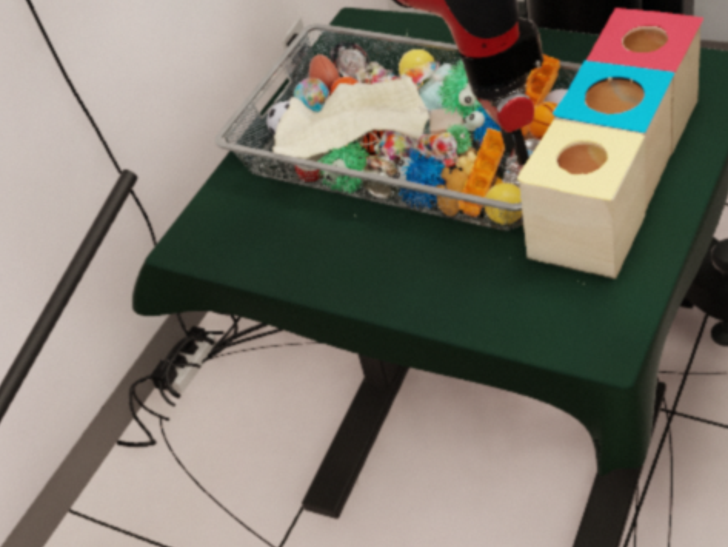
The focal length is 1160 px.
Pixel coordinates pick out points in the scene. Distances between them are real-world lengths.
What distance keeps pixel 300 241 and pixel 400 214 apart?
6.05 inches

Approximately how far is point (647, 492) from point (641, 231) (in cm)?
73.6

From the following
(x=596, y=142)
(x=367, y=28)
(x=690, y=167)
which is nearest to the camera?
(x=596, y=142)

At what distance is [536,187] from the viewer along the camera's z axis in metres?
1.516

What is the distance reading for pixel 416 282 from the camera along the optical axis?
64.30 inches

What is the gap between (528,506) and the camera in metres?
2.199

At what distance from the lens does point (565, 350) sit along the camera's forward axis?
4.938 feet

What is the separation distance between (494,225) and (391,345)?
0.237 m

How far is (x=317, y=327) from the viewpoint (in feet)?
5.444

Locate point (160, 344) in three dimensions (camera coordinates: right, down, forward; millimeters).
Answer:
(-446, 155, 2557)

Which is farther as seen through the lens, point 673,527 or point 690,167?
point 673,527

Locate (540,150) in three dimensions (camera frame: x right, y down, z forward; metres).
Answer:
(0.236, -0.164, 1.552)

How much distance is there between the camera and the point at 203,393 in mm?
2530

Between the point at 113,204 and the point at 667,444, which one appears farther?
the point at 667,444

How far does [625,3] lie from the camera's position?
2121mm

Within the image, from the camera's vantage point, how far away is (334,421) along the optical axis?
241.6 centimetres

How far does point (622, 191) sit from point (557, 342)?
0.212 m
